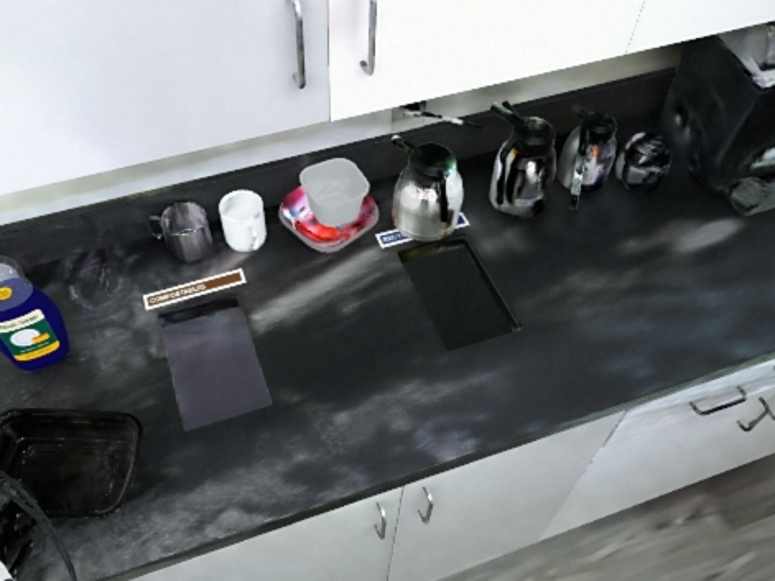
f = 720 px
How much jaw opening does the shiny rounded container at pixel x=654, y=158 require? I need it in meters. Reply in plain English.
For the shiny rounded container at pixel x=654, y=158, the width is 0.10 m.
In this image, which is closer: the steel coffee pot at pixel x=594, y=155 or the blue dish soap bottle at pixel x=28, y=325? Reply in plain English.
The nearer to the camera, of the steel coffee pot at pixel x=594, y=155 and the blue dish soap bottle at pixel x=28, y=325, is the blue dish soap bottle.
